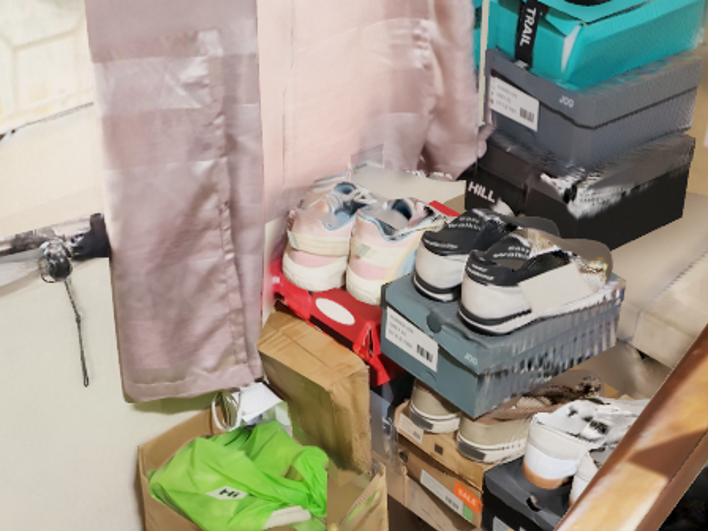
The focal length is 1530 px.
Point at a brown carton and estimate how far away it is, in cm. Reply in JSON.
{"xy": [343, 411], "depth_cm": 206.7}
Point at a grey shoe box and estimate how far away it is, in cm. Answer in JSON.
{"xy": [580, 346], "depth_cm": 208.5}
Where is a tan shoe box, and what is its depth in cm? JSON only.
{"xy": [460, 492], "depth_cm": 212.4}
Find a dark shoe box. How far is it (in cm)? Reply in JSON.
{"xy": [662, 158], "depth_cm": 222.1}
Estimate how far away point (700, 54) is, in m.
2.279
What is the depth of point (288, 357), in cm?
206.1
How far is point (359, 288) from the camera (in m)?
2.109
